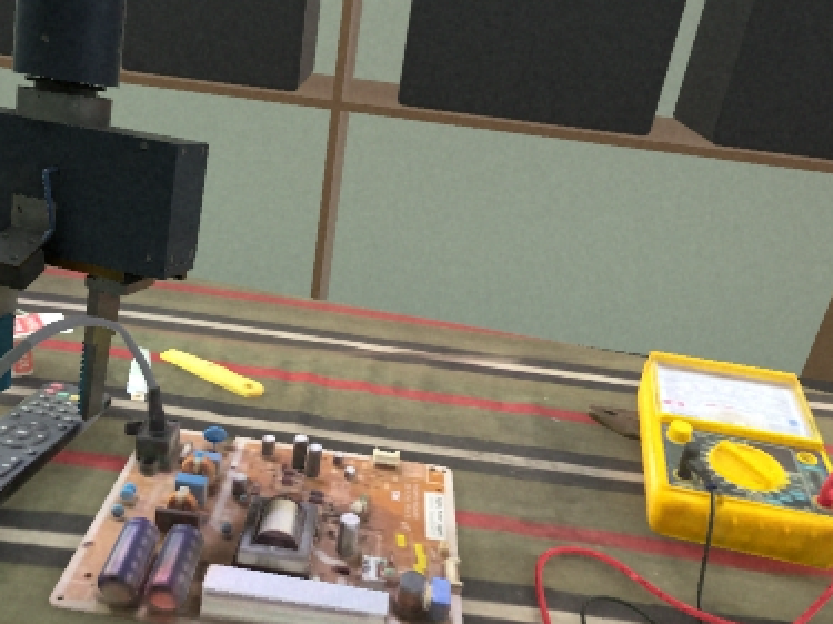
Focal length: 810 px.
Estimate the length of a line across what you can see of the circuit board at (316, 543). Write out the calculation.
True span: about 19.4 cm
Edge pixels: (101, 508), (459, 567)
Span in the image = sqrt((459 - 101)^2 + (567 - 508)^2) = 363 px
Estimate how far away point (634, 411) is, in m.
0.593
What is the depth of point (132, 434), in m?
0.502
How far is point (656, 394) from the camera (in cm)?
54.0
